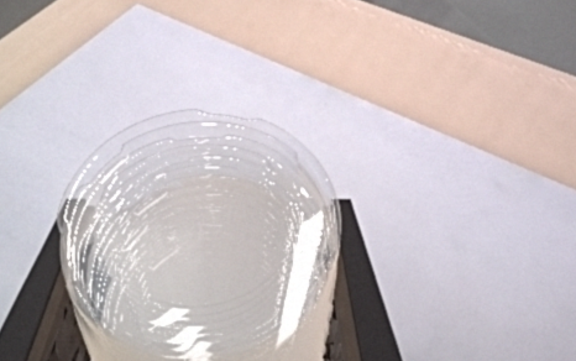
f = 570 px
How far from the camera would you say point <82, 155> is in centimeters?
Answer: About 33 cm
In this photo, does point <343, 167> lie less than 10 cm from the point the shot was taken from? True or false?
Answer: False
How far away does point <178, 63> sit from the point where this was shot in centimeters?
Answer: About 38 cm
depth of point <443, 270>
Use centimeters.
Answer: About 30 cm
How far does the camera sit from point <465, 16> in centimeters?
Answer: About 149 cm
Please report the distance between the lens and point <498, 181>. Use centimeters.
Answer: About 34 cm
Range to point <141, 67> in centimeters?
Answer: About 38 cm
